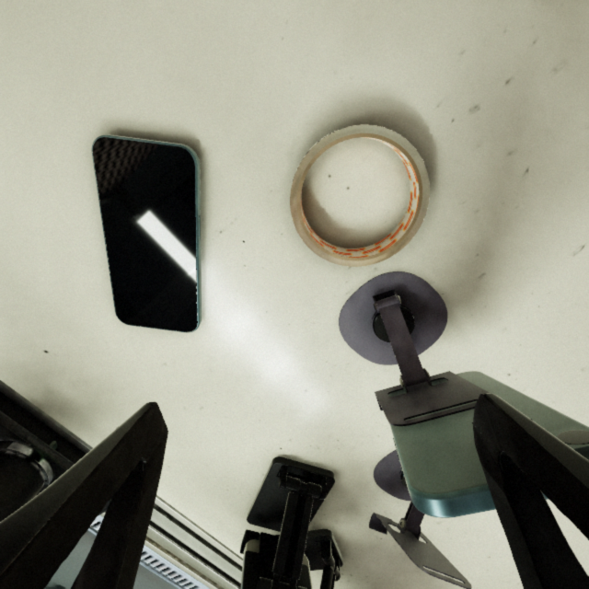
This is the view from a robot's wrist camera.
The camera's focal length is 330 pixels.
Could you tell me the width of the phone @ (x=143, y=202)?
73 mm
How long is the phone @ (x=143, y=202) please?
146 mm
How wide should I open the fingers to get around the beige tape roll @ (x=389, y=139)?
89 mm
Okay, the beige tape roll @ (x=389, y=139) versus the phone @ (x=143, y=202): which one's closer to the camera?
the beige tape roll
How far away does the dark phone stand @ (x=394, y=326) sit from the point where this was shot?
247 mm
